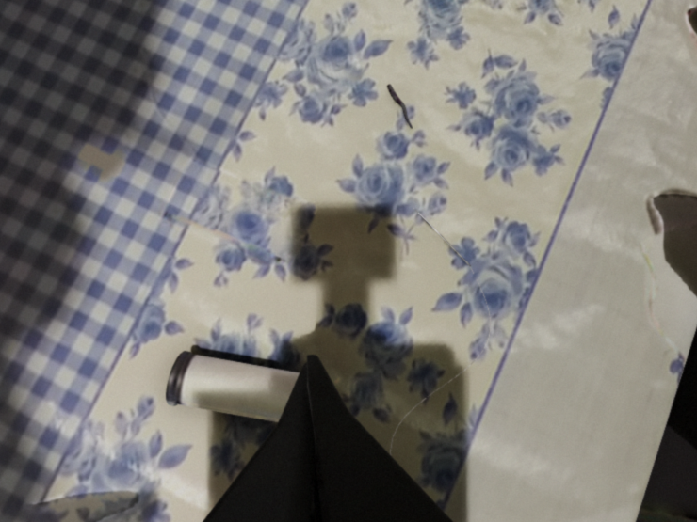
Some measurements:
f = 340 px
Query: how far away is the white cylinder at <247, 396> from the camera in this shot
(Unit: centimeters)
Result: 12.6 centimeters from the camera.
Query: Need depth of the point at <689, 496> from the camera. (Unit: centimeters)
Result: That's 21.3 centimeters.
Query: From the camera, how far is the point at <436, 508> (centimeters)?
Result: Approximately 4.9 centimeters.
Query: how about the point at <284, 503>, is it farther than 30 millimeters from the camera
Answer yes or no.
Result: Yes
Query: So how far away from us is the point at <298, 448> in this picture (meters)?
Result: Maybe 0.063 meters.
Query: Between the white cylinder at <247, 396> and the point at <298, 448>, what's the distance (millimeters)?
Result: Looks like 71 millimeters.
